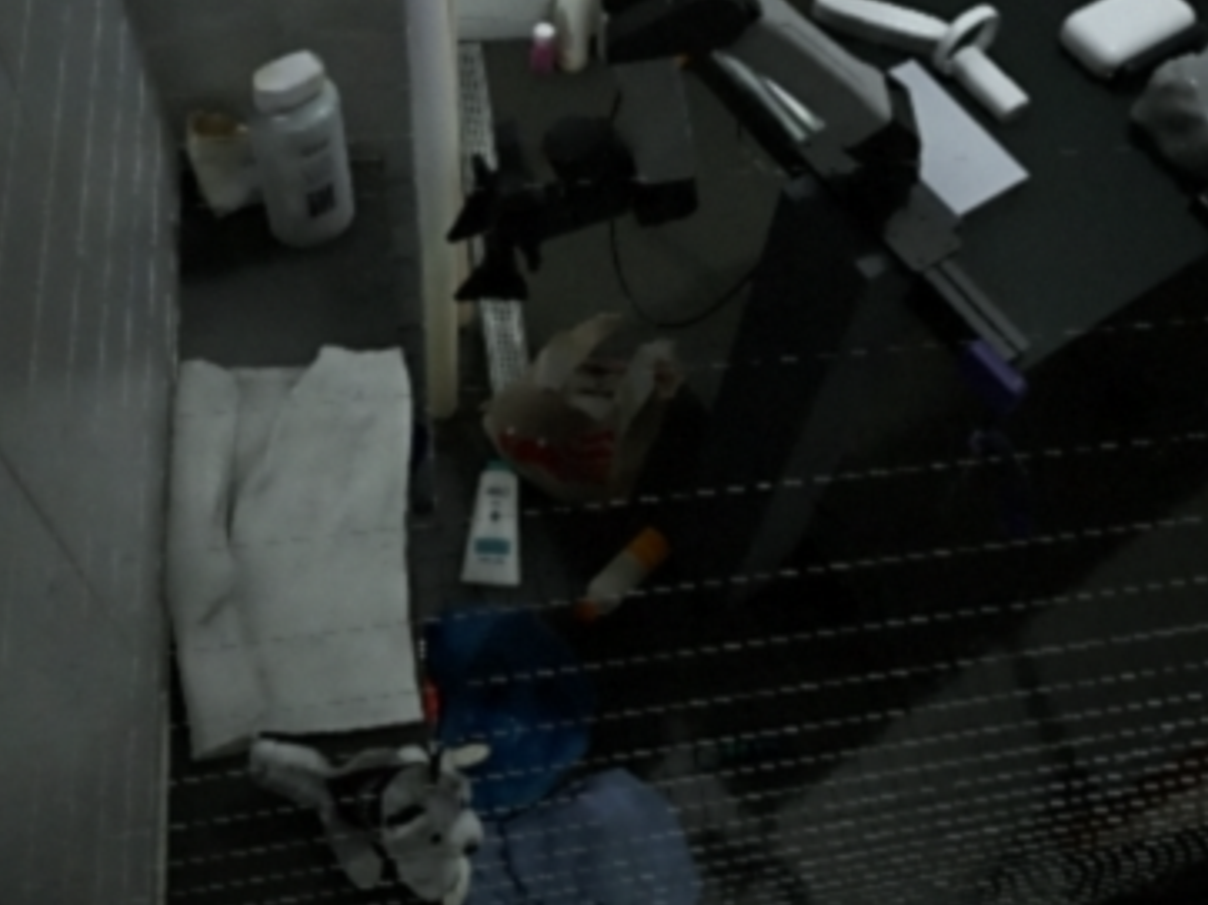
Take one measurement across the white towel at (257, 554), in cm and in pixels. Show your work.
Physical size: about 20.0 cm
Edge pixels: (166, 558), (403, 548)
Size in the image = sqrt((403 - 166)^2 + (558 - 548)^2) = 237 px
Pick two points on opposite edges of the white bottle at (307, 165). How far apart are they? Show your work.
Physical size: about 8.4 cm
Edge pixels: (261, 175), (346, 158)
Size in the image = sqrt((346 - 261)^2 + (175 - 158)^2) = 87 px
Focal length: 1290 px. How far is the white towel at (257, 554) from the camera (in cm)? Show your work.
Distance from the camera = focal length * physical size / size in the image = 1290 * 20.0 / 237 = 108.9 cm
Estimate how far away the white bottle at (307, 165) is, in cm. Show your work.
Distance from the camera = focal length * physical size / size in the image = 1290 * 8.4 / 87 = 124.6 cm
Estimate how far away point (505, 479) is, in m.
2.192
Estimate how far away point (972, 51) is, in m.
1.589
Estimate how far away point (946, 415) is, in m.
2.425
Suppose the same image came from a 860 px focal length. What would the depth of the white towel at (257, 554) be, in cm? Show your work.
Distance from the camera = focal length * physical size / size in the image = 860 * 20.0 / 237 = 72.6 cm
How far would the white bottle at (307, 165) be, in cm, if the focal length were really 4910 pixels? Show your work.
Distance from the camera = focal length * physical size / size in the image = 4910 * 8.4 / 87 = 474.1 cm
